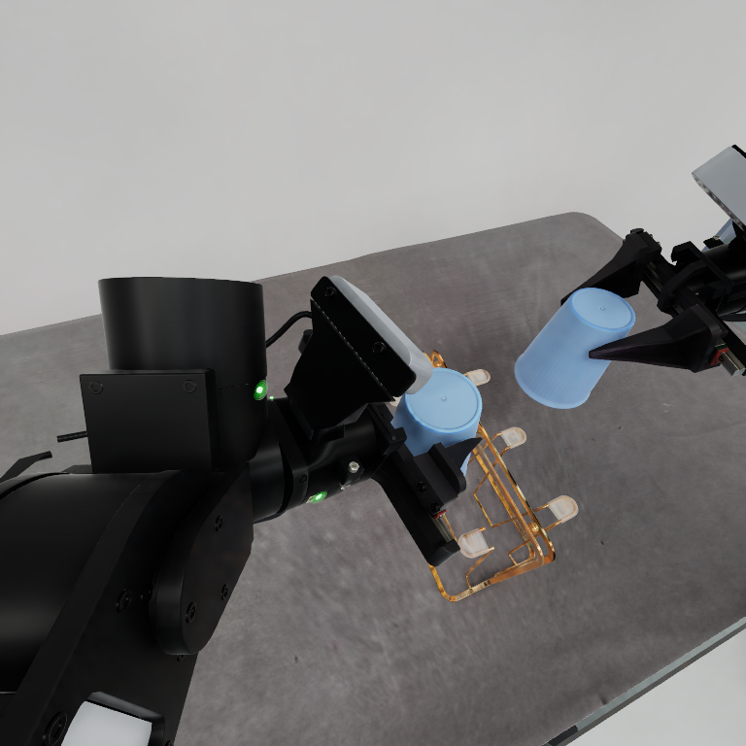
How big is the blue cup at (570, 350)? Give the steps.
True size ≈ 12.6 cm
Edges: (537, 401), (610, 291)
Apparent size = √((610 − 537)² + (401 − 291)²) = 132 px
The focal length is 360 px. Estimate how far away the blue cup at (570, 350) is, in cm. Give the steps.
Distance = focal length × true size ÷ apparent size = 360 × 12.6 ÷ 132 = 34.4 cm
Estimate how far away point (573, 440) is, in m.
0.54
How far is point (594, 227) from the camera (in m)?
0.88
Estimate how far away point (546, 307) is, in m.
0.71
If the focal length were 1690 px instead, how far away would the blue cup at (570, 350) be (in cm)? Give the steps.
Distance = focal length × true size ÷ apparent size = 1690 × 12.6 ÷ 132 = 161.3 cm
